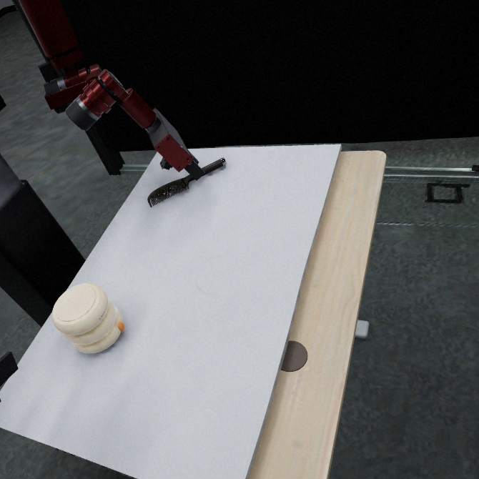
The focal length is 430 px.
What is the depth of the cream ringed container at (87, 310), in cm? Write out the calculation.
True size ≈ 12.8 cm
Opposite edges: (63, 292), (112, 343)
Size in pixels = √((112 − 63)² + (343 − 292)²) = 71 px
Depth = focal length × true size / size in pixels = 430 × 12.8 / 71 = 77.5 cm
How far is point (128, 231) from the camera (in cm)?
101.0
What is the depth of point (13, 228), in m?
0.956
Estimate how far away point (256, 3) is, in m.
1.585
